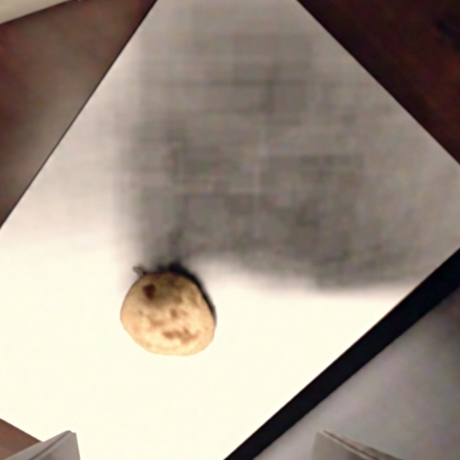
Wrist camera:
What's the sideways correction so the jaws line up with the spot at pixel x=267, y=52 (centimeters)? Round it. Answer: Right 3 centimetres.
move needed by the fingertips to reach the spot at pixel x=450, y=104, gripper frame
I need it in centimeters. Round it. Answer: Right 9 centimetres / up 7 centimetres / forward 8 centimetres.
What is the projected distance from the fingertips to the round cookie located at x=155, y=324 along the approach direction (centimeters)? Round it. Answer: 6 centimetres.
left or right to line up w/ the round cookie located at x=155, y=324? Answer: Left.
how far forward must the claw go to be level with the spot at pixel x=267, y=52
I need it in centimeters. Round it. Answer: 8 centimetres.
